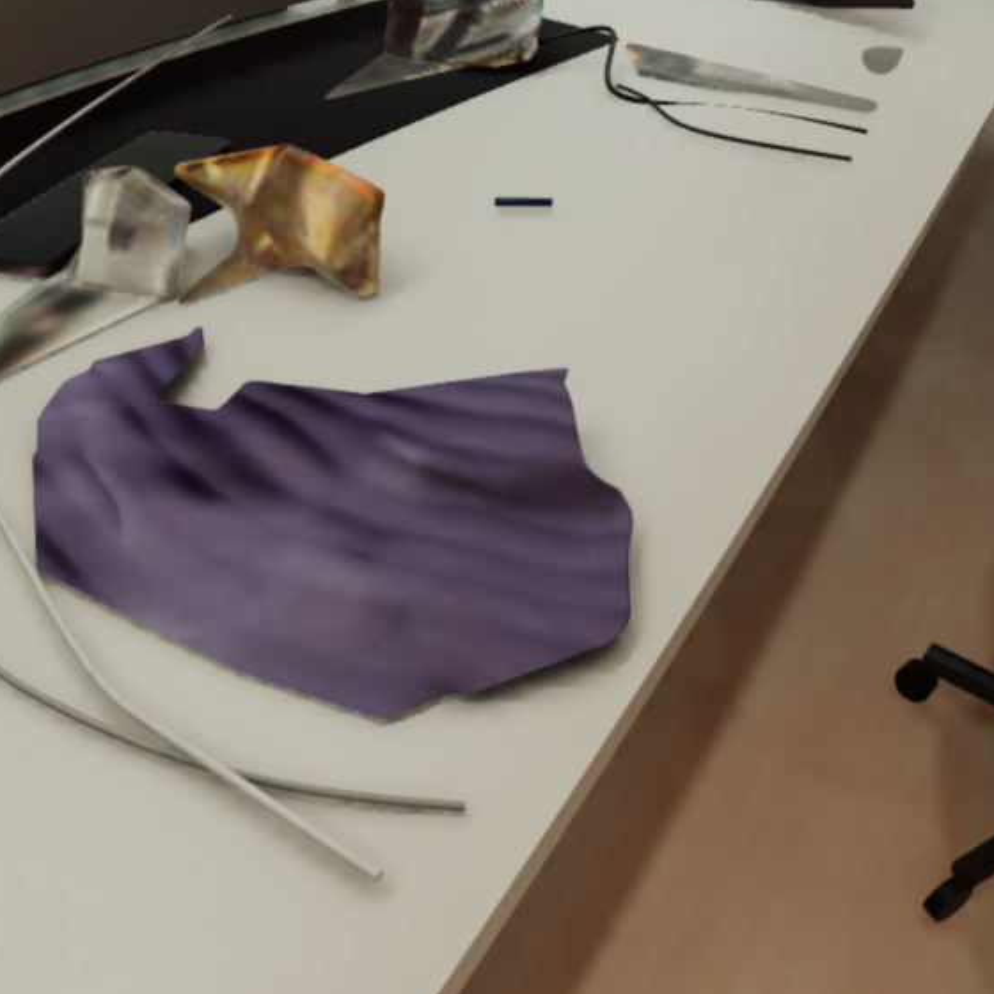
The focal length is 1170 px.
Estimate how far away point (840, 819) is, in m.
1.36
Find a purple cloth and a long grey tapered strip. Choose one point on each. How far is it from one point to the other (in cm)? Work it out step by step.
Purple cloth: at (325, 494), depth ≈ 47.8 cm
Long grey tapered strip: at (645, 59), depth ≈ 118.9 cm
Difference across the image ≈ 47.4 cm
Depth difference = 118.9 - 47.8 = 71.1 cm
Distance = √(difference across the image² + depth difference²) = √(47.4² + 71.1²) = 85.5 cm
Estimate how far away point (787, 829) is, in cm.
133.6
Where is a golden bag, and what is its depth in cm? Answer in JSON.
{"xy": [295, 222], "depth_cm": 64.3}
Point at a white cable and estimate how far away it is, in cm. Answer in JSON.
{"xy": [158, 730], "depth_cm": 37.2}
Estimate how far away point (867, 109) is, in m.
1.19
